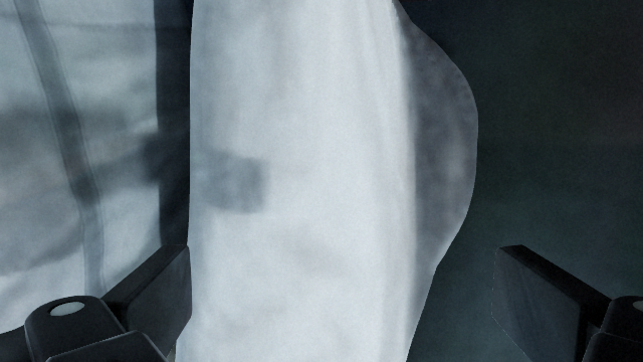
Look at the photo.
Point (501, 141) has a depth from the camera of 101.7 cm.
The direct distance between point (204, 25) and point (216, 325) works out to 12.7 cm.
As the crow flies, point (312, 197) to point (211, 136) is 4.9 cm.
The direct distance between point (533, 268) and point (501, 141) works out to 101.1 cm.
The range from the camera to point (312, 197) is 17.5 cm.
